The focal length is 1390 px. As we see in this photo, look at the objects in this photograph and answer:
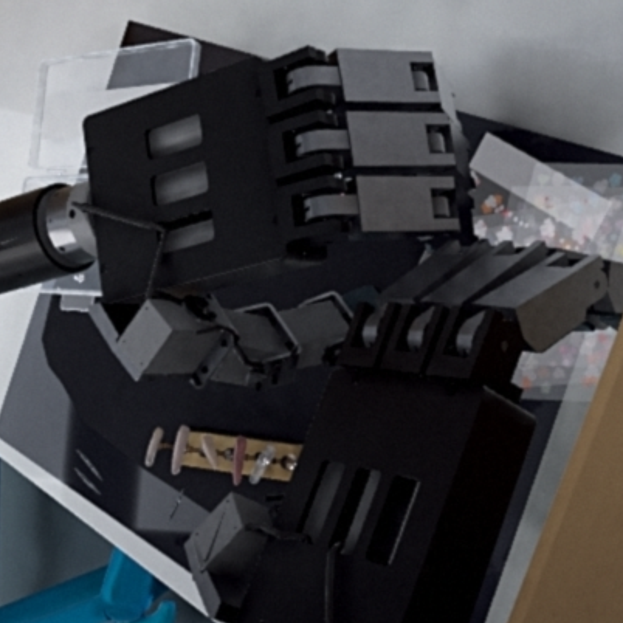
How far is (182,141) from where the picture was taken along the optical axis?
71.0cm

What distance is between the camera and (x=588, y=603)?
31.1cm

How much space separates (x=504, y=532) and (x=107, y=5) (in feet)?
1.72

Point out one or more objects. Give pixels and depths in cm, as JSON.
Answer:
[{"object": "wooden strip", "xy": [276, 462], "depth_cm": 83.3}]

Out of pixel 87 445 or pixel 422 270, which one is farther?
pixel 87 445

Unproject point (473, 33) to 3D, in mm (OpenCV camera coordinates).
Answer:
(94, -162, 804)

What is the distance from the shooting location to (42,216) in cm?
75.7

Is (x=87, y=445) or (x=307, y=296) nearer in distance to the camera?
(x=307, y=296)

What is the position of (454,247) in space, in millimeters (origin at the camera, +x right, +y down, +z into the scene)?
(68, -30, 658)

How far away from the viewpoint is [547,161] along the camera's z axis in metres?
0.76

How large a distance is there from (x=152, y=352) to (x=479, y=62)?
26.1cm

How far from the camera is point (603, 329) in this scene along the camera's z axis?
69.4cm

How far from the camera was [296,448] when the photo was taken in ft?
2.77

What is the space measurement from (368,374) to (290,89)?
0.15m

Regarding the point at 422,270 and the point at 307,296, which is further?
the point at 307,296

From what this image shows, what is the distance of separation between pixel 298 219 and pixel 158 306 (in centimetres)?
9.0

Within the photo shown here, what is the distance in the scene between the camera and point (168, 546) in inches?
35.99

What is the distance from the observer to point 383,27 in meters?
0.85
